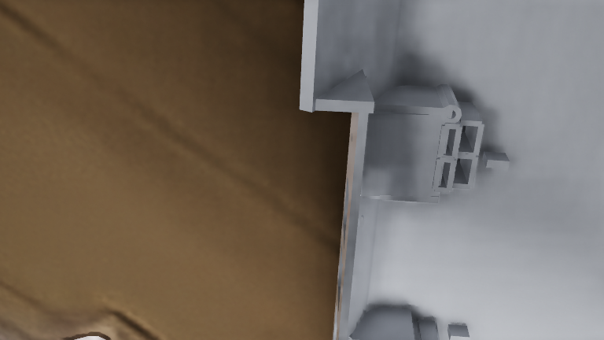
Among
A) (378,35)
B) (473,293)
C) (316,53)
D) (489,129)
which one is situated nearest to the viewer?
(316,53)

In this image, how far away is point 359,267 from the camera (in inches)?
5.95

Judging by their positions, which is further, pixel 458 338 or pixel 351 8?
pixel 458 338

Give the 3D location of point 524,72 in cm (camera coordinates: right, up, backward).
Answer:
(4.9, 2.1, -13.9)

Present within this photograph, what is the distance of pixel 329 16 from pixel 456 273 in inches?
3.47

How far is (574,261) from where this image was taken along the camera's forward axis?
0.159m

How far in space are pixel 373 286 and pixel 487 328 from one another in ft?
0.112

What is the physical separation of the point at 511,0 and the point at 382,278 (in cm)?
7.5

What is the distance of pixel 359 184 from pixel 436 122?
1.17 inches

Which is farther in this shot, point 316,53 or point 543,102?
point 543,102

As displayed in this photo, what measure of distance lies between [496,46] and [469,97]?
1.3cm

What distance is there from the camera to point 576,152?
0.146 m

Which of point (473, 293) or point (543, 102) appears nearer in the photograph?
point (543, 102)

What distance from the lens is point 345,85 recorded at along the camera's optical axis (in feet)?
0.365

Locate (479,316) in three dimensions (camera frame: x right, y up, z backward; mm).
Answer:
(47, -39, -169)

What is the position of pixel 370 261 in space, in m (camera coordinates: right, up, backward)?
(0.017, -0.023, -0.159)

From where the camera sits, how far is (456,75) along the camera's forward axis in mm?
140

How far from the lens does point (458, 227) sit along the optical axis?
0.516 ft

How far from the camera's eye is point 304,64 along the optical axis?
0.101 m

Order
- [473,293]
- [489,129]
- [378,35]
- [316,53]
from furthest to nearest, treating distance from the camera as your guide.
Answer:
[473,293]
[489,129]
[378,35]
[316,53]

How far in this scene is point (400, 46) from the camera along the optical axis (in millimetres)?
137

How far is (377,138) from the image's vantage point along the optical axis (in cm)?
13.2

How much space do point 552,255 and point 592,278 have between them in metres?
0.013
